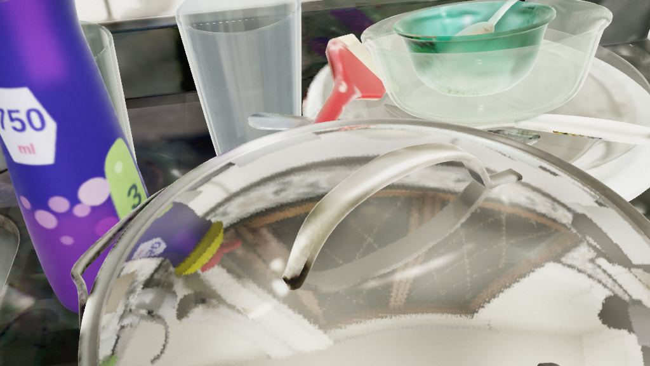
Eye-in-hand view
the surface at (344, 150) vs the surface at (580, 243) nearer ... surface at (580, 243)
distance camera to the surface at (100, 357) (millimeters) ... 223
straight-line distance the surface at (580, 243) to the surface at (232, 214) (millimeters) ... 130
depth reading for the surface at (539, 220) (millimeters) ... 236
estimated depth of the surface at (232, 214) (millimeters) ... 247
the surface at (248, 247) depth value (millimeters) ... 229
